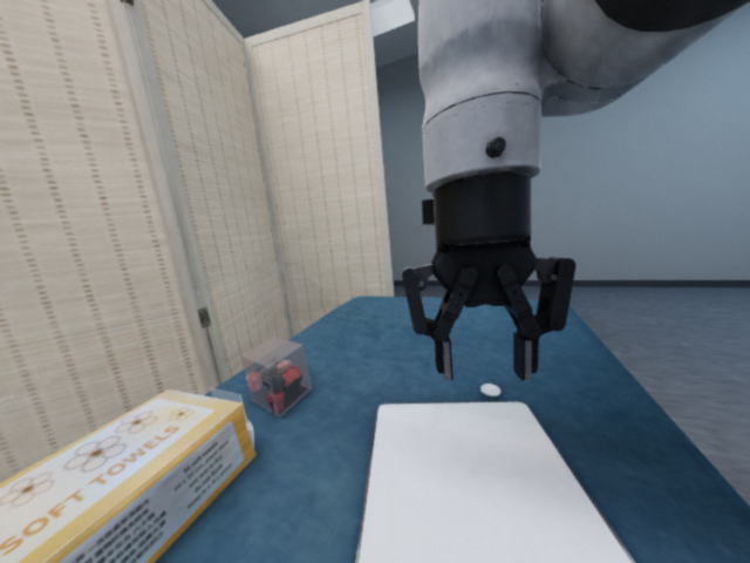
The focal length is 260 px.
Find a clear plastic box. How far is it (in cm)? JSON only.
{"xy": [267, 361], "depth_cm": 40.3}
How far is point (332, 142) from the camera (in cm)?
100.5
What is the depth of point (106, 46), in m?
0.545
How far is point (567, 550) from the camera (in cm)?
21.5
